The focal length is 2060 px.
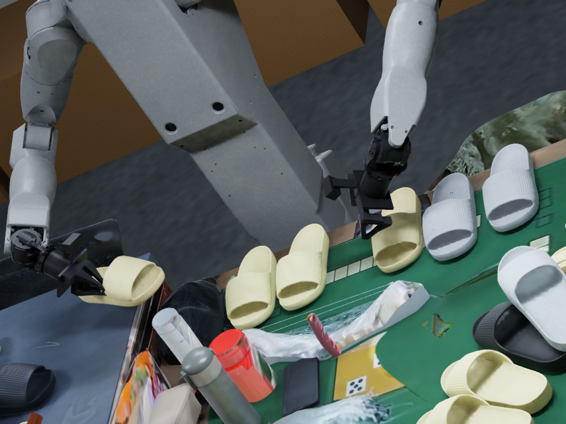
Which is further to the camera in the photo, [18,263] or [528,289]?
[18,263]

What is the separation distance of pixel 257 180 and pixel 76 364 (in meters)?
0.578

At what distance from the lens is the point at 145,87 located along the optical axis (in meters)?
4.391

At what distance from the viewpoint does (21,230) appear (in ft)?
14.612

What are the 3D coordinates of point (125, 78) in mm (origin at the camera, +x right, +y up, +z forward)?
(-334, 284, 4382)

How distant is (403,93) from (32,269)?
941 millimetres

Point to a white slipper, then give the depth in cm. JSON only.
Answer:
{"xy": [515, 165], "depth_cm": 428.0}

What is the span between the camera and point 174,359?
4.419 metres

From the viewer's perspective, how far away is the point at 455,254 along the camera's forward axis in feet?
13.638

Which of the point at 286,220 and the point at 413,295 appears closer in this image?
the point at 413,295

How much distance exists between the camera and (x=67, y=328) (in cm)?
457.4

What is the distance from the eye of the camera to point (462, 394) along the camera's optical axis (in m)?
3.729

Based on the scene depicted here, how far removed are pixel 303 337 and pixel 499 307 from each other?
1.693 feet

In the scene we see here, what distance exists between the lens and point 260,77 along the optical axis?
460.6 centimetres

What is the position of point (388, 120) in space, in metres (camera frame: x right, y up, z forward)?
(0.208, 0.181, 4.054)

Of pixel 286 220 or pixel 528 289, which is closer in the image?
pixel 528 289

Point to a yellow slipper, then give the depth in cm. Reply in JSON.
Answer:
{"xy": [132, 287], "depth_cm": 440.2}

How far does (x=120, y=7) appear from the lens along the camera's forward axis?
168.30 inches

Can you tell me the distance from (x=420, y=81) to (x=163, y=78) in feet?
1.936

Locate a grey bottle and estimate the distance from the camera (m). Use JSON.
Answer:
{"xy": [226, 399], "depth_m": 4.044}
